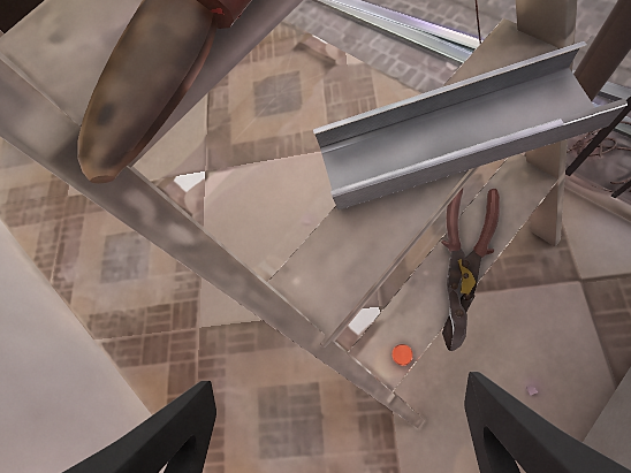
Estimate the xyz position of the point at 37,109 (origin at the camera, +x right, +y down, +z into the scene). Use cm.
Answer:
(-9.8, -4.5, 13.6)

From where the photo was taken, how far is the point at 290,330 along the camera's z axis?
282mm

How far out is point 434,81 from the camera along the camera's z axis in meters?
0.90

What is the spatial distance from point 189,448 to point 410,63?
3.363 feet

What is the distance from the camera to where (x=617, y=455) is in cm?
44.8

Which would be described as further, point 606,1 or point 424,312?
point 606,1

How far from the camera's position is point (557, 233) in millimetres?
659

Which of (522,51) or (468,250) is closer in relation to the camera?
(522,51)

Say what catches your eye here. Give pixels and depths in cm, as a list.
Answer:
- tin snips (466, 265): 49.2 cm
- pliers (159, 54): 12.7 cm

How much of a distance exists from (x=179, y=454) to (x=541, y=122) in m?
0.39

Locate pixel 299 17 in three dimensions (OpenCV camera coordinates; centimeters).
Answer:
(-3.9, -65.6, 107.9)

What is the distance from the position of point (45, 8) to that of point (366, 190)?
0.24m

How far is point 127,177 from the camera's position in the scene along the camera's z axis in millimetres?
163

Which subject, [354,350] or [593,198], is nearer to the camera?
[354,350]

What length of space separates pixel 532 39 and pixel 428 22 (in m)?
0.72

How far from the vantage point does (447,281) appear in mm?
503

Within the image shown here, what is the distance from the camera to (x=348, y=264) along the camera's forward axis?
0.33m

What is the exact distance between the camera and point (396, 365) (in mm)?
492
